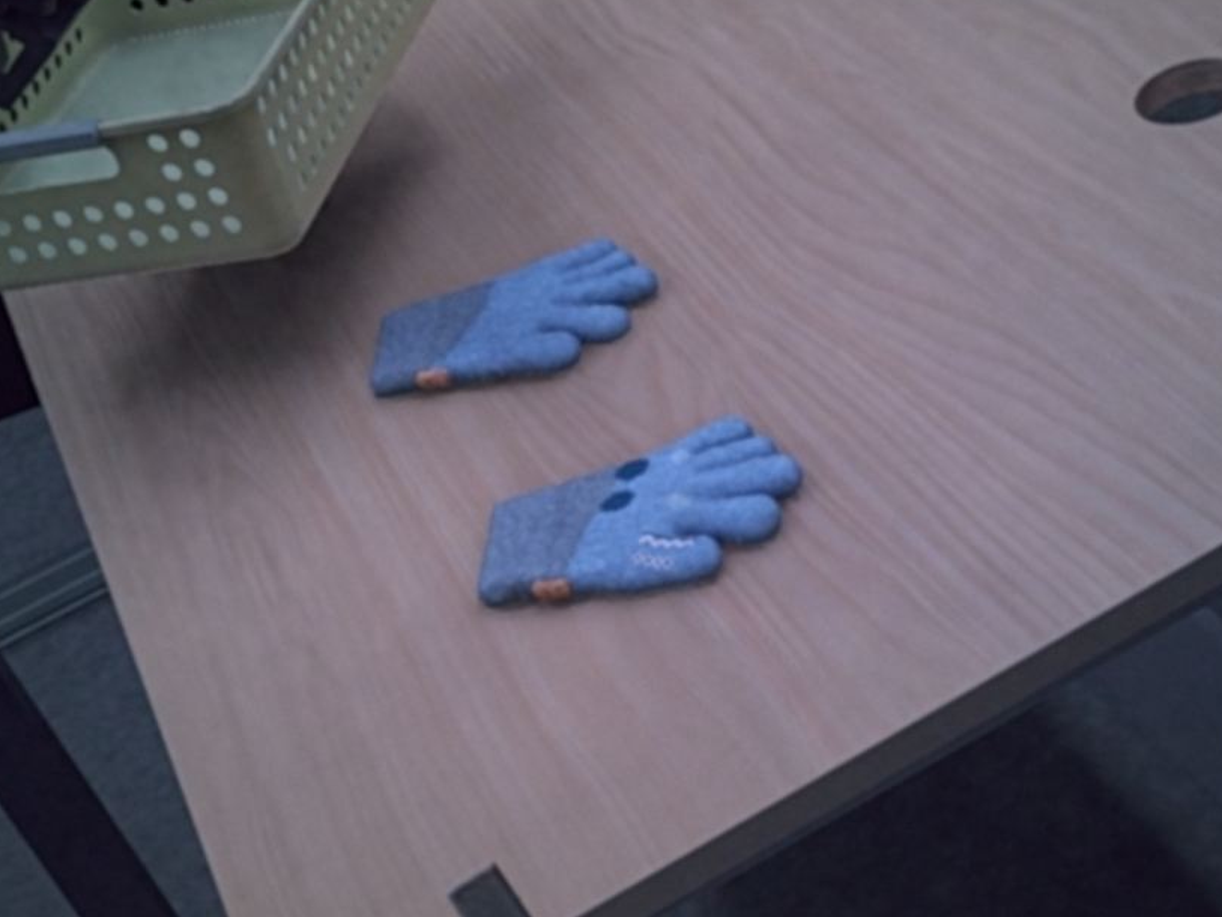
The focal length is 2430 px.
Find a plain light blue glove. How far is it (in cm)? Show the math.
Location: (409, 354)
Opposite edges: (369, 378), (656, 277)
Apparent span = sqrt((656 - 369)**2 + (378 - 277)**2) = 304 px
Real span ~ 13.7 cm
Distance = focal length * real span / apparent span = 2430 * 13.7 / 304 = 109.5 cm
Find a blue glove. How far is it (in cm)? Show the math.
Location: (701, 499)
Opposite edges: (478, 587), (800, 466)
Apparent span = sqrt((800 - 478)**2 + (587 - 466)**2) = 344 px
Real span ~ 13.3 cm
Distance = focal length * real span / apparent span = 2430 * 13.3 / 344 = 94.0 cm
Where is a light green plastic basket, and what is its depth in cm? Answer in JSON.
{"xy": [107, 146], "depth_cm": 101.4}
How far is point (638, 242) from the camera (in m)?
1.121
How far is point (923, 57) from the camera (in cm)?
116.1
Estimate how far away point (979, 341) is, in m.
0.967
